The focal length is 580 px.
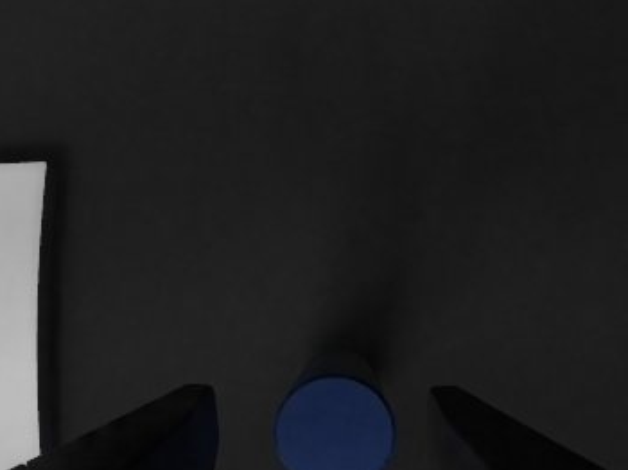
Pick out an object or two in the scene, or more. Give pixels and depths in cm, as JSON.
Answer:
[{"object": "blue cylinder", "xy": [323, 429], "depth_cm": 7.2}]

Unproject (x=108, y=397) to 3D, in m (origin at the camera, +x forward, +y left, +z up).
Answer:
(0.123, 0.047, -0.037)

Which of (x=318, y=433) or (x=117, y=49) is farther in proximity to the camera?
(x=117, y=49)

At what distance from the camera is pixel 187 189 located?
0.419 ft

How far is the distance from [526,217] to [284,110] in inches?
2.36

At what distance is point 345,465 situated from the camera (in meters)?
0.071

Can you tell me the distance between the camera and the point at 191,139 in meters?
0.129

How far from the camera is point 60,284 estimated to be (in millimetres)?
126

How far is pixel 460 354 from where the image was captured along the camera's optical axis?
120 mm

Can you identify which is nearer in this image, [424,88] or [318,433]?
[318,433]

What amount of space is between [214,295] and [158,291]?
0.042 ft

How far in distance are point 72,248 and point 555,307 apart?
0.365ft

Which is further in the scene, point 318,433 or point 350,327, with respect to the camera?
point 350,327

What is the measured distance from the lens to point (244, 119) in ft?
0.424

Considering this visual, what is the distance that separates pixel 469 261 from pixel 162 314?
0.069 metres

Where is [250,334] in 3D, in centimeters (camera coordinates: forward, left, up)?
(12.3, 1.4, -2.1)

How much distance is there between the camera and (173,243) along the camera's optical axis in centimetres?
12.6

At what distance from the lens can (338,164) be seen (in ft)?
0.416
